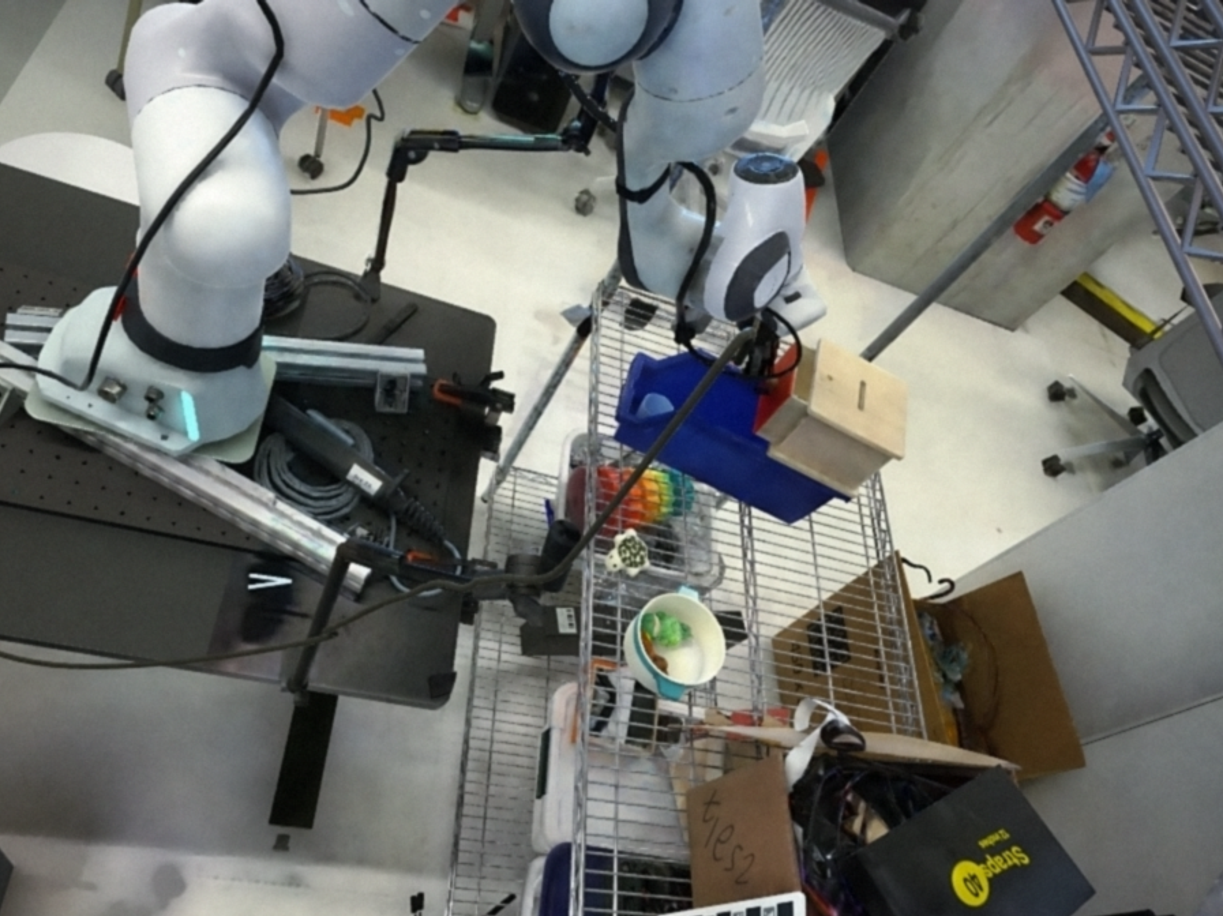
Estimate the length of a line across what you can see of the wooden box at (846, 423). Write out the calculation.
Actual size ≈ 20.6 cm
Edges: (770, 383), (905, 455)
Size in pixels = √((905 − 770)² + (455 − 383)²) = 153 px
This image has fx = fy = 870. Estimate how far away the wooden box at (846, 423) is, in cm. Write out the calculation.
Depth = focal length × actual size / size in pixels = 870 × 20.6 / 153 = 117.1 cm
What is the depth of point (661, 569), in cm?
179.7
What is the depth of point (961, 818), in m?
0.908
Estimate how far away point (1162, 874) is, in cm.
152.6
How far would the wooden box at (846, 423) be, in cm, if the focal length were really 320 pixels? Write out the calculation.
Depth = focal length × actual size / size in pixels = 320 × 20.6 / 153 = 43.1 cm
